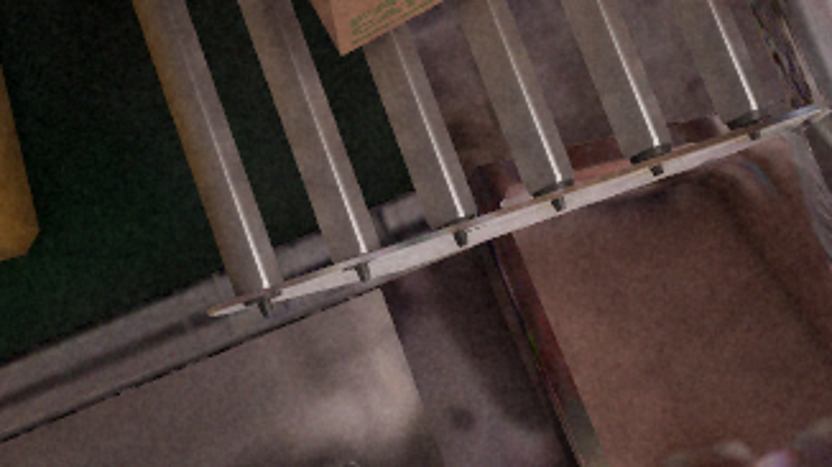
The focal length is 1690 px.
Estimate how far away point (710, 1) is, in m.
0.877
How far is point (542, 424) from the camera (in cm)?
139.0
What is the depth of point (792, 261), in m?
1.311
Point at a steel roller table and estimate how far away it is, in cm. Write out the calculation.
Location: (450, 236)
Opposite edges: (240, 311), (828, 101)
Span in pixels = √((828 − 240)² + (311 − 101)²) = 624 px
Physical span ≈ 32.0 cm
Depth = focal length × physical span ÷ span in pixels = 1690 × 32.0 ÷ 624 = 86.7 cm
